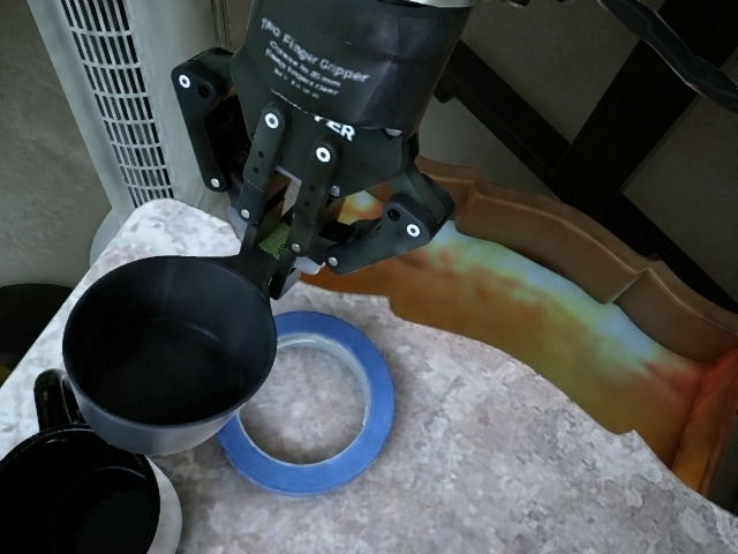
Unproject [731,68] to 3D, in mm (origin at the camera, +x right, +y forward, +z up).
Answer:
(486, 1054, 279)

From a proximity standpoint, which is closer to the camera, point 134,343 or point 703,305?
point 134,343

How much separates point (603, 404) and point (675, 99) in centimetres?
34.3

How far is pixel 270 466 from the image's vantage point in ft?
1.460

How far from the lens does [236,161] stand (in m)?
0.359

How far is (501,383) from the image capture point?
505 millimetres

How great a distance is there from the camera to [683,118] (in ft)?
2.947

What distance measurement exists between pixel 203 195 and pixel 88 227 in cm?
29.8

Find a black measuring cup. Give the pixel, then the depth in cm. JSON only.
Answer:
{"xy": [166, 349], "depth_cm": 36.1}

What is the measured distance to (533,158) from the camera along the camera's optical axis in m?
1.104

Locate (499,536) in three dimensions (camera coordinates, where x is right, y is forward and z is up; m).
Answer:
(0.078, 0.469, -0.154)

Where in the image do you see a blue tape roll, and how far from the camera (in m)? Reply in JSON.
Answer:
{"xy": [330, 337], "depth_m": 0.478}

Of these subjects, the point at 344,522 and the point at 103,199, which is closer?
the point at 344,522

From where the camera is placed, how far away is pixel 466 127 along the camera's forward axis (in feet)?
4.063

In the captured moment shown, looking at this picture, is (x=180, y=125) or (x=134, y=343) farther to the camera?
(x=180, y=125)

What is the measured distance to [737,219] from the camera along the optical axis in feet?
4.024

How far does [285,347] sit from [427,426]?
0.101m

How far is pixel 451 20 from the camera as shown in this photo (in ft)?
0.854

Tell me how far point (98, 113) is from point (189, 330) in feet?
1.422
